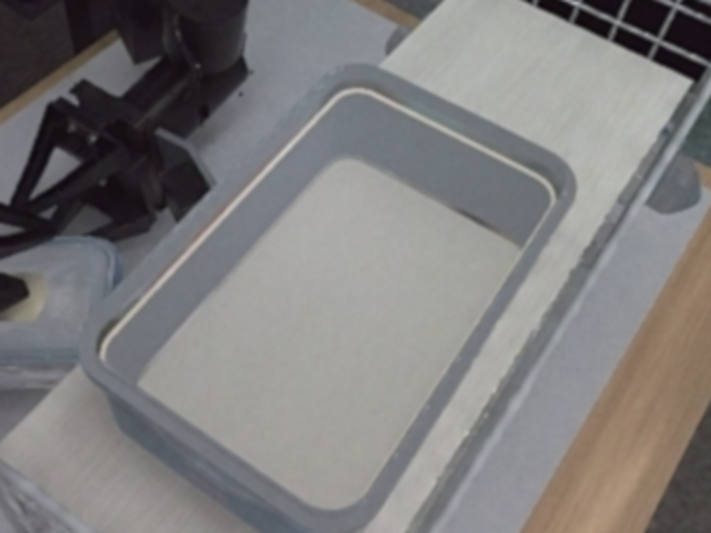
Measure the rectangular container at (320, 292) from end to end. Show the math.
Real size ≈ 19.7 cm
Edges: (186, 481), (453, 104)
Size in pixels = √((453 − 186)² + (481 − 104)²) = 462 px
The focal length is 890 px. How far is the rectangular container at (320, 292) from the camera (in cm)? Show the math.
Distance from the camera = focal length × real size / size in pixels = 890 × 19.7 / 462 = 38.0 cm
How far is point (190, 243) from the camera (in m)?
0.359
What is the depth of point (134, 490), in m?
0.343
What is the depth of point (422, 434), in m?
0.300
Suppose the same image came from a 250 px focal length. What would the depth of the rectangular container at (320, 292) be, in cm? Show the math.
Distance from the camera = focal length × real size / size in pixels = 250 × 19.7 / 462 = 10.7 cm
